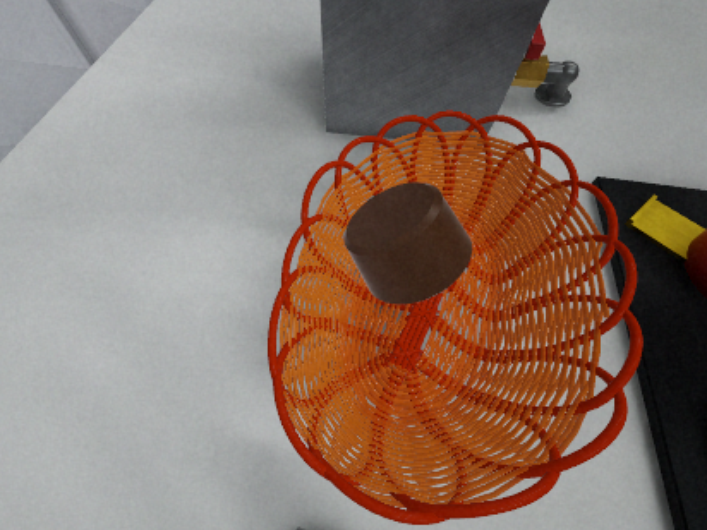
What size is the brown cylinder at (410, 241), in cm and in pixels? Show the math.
Physical size ≈ 4.8 cm
Edges: (358, 270), (456, 217)
Size in pixels = √((456 − 358)² + (270 − 217)²) = 111 px
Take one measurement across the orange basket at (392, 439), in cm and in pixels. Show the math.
Physical size ≈ 17.5 cm
Edges: (433, 115), (471, 517)
Size in pixels = √((471 − 433)² + (517 − 115)²) = 404 px
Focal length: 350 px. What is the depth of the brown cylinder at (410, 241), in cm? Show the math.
Distance = focal length × physical size / size in pixels = 350 × 4.8 / 111 = 15.1 cm
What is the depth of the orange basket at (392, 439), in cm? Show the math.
Distance = focal length × physical size / size in pixels = 350 × 17.5 / 404 = 15.2 cm
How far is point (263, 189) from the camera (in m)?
0.231
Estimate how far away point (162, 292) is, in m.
0.194
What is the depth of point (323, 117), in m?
0.268
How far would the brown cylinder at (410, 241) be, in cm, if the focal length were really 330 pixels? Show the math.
Distance = focal length × physical size / size in pixels = 330 × 4.8 / 111 = 14.3 cm
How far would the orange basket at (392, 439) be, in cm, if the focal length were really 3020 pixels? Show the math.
Distance = focal length × physical size / size in pixels = 3020 × 17.5 / 404 = 130.8 cm
